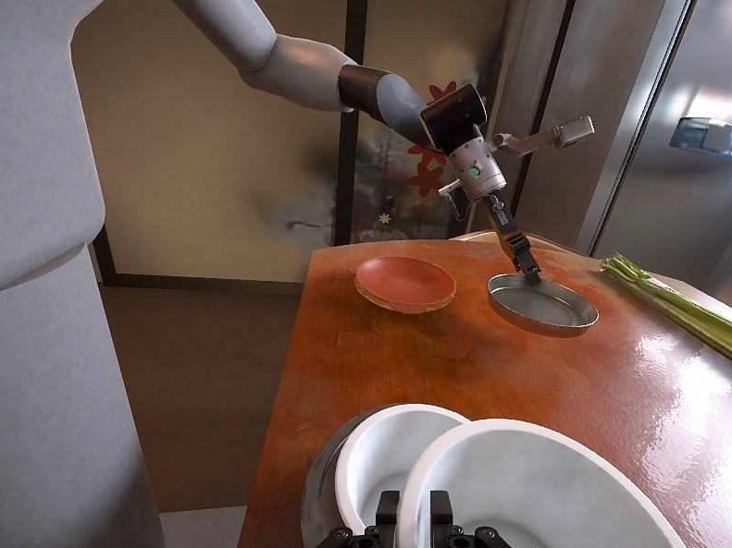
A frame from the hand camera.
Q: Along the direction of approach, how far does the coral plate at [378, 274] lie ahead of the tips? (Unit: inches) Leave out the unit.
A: 16.4
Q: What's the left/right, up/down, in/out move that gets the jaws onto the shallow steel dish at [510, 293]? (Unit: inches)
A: 5.1 to the right, 4.3 up, 13.5 forward
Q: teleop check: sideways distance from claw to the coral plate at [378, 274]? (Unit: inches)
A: 2.5 to the left
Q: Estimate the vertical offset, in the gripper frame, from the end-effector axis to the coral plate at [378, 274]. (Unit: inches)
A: 5.7 up
